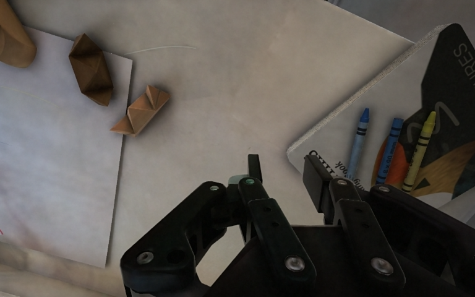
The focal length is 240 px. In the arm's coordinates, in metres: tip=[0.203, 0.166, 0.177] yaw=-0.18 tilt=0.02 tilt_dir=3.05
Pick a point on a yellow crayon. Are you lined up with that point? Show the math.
Yellow crayon: pixel (431, 125)
Spot straight below the gripper: (269, 128)
Offset right in the image: about 0.146 m
Offset up in the image: about 0.015 m
Image right, in the arm's axes = (cos(yaw), sin(yaw)) = (cos(-0.18), sin(-0.18)) = (0.984, -0.179)
Image up, in the arm's axes = (-sin(yaw), cos(yaw)) = (0.179, 0.984)
Move = offset right * image right + offset up * image up = 0.146 * (0.984, -0.179) + 0.015 * (0.179, 0.984) = (0.146, -0.011) m
New position = tip + move = (0.203, 0.166) + (0.146, -0.011) = (0.349, 0.155) m
Length of the move = sqrt(0.146^2 + (-0.011)^2) = 0.146 m
Lined up (within 0.02 m)? 0.146 >= 0.02, so no
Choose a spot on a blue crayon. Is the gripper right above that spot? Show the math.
Blue crayon: pixel (362, 127)
Spot straight below the gripper: (269, 128)
Offset right in the image: about 0.083 m
Offset up in the image: about 0.011 m
Image right, in the arm's axes = (cos(yaw), sin(yaw)) = (cos(-0.18), sin(-0.18)) = (0.984, -0.179)
Image up, in the arm's axes = (-sin(yaw), cos(yaw)) = (0.179, 0.984)
Move = offset right * image right + offset up * image up = 0.083 * (0.984, -0.179) + 0.011 * (0.179, 0.984) = (0.084, -0.004) m
New position = tip + move = (0.203, 0.166) + (0.084, -0.004) = (0.287, 0.162) m
Length of the move = sqrt(0.084^2 + (-0.004)^2) = 0.084 m
Lined up (within 0.02 m)? 0.084 >= 0.02, so no
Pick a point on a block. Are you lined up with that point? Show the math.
Block: pixel (156, 97)
Spot straight below the gripper: (269, 128)
Offset right in the image: about -0.110 m
Offset up in the image: about 0.034 m
Image right, in the arm's axes = (cos(yaw), sin(yaw)) = (cos(-0.18), sin(-0.18)) = (0.984, -0.179)
Image up, in the arm's axes = (-sin(yaw), cos(yaw)) = (0.179, 0.984)
Move = offset right * image right + offset up * image up = -0.110 * (0.984, -0.179) + 0.034 * (0.179, 0.984) = (-0.102, 0.053) m
New position = tip + move = (0.203, 0.166) + (-0.102, 0.053) = (0.101, 0.219) m
Length of the move = sqrt((-0.102)^2 + 0.053^2) = 0.115 m
Lined up (within 0.02 m)? 0.115 >= 0.02, so no
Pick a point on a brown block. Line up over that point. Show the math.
Brown block: pixel (93, 64)
Spot straight below the gripper: (269, 128)
Offset right in the image: about -0.163 m
Offset up in the image: about 0.063 m
Image right, in the arm's axes = (cos(yaw), sin(yaw)) = (cos(-0.18), sin(-0.18)) = (0.984, -0.179)
Image up, in the arm's axes = (-sin(yaw), cos(yaw)) = (0.179, 0.984)
Move = offset right * image right + offset up * image up = -0.163 * (0.984, -0.179) + 0.063 * (0.179, 0.984) = (-0.149, 0.091) m
New position = tip + move = (0.203, 0.166) + (-0.149, 0.091) = (0.054, 0.257) m
Length of the move = sqrt((-0.149)^2 + 0.091^2) = 0.175 m
Lined up already (within 0.02 m)? 0.175 >= 0.02, so no
